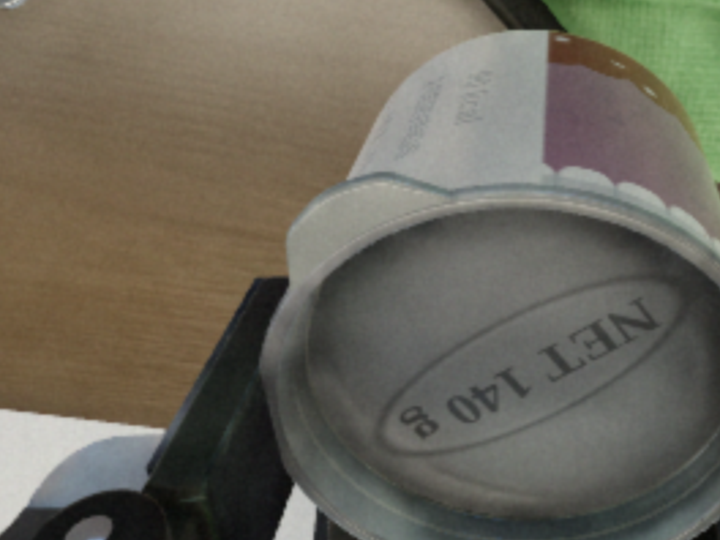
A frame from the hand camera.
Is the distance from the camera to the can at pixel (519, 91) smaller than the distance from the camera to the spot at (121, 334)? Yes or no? yes
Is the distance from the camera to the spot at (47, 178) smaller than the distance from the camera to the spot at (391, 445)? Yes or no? no
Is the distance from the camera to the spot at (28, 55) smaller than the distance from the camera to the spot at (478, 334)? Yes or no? no
